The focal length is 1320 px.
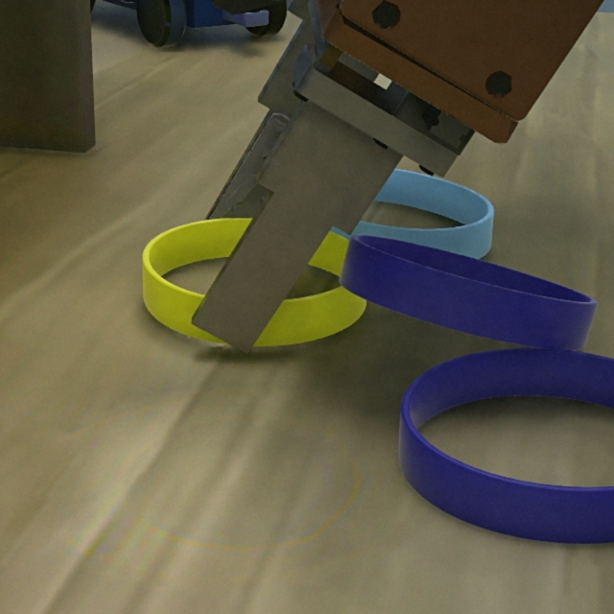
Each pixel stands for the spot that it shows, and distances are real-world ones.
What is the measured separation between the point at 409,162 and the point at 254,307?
7.45 inches

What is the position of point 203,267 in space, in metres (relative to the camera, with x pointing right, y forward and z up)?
(-0.030, 0.384, 0.012)

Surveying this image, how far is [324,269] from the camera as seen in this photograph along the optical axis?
0.381 metres

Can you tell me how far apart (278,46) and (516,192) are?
26.6 cm

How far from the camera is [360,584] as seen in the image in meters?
0.236

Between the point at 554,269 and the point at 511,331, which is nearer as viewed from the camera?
the point at 511,331

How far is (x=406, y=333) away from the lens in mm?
342

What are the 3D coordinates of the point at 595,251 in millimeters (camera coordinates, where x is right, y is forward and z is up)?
(89, 404, 17)

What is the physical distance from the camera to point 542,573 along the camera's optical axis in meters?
0.241

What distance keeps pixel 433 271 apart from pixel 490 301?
14 millimetres

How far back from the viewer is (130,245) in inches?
15.75

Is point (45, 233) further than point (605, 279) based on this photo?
Yes

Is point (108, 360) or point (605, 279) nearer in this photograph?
point (108, 360)

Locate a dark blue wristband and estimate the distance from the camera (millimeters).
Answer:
(555, 511), 247 millimeters

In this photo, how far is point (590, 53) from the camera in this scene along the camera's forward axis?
0.694m

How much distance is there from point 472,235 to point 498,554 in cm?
15.8

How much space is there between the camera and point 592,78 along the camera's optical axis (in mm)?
636

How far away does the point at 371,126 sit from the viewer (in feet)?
0.915
